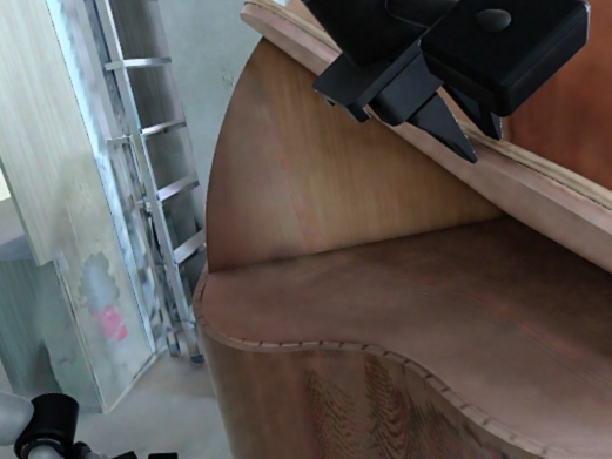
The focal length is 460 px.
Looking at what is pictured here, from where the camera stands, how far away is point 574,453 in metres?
0.279

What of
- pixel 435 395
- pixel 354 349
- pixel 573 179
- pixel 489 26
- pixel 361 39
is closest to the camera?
pixel 489 26

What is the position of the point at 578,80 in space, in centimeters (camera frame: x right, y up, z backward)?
(25.4, 14.1, -43.4)

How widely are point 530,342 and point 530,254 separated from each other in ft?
0.526

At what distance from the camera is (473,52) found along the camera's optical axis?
162 millimetres

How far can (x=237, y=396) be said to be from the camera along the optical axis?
460 mm

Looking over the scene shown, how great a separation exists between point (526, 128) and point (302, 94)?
0.265m

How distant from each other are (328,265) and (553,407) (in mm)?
292

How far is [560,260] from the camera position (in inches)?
19.08

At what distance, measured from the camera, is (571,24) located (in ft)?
0.497

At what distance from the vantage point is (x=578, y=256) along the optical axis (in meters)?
0.485

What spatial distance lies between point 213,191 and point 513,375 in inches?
14.86

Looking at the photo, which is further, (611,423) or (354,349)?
(354,349)

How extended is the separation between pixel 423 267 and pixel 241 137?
26.0 centimetres

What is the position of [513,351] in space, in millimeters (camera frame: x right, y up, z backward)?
(157, -91, -367)

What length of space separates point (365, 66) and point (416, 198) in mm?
375

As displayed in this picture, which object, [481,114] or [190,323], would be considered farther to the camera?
[190,323]

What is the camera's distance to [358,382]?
0.409 m

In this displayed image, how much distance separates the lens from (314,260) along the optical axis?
0.587 meters

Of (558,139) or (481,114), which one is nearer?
(481,114)

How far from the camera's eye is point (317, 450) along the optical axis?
448 mm

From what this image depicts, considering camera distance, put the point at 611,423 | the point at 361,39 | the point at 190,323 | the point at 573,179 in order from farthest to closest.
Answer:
the point at 190,323, the point at 611,423, the point at 573,179, the point at 361,39

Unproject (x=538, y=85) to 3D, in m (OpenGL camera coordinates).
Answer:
(0.083, 0.052, -0.166)
